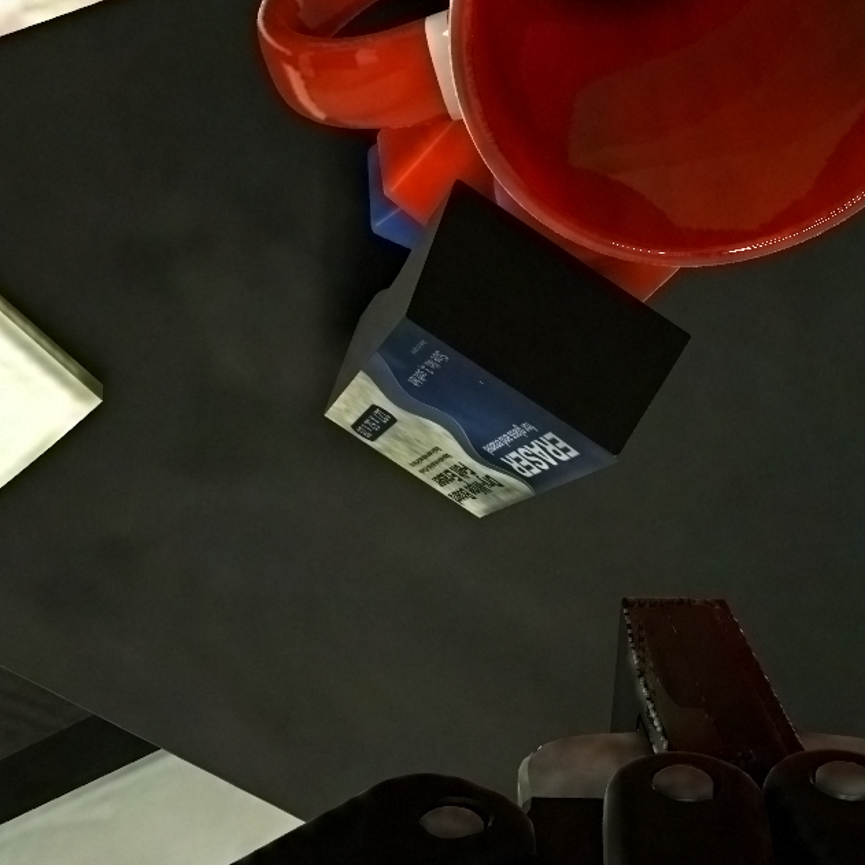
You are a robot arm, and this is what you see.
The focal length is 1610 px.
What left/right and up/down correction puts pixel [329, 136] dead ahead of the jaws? left: 1.8 inches, up: 0.9 inches
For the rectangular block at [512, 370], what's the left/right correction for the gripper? left: 0.3 inches
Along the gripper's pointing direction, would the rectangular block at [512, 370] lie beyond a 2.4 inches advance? yes
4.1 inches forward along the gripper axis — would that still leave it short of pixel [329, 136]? yes
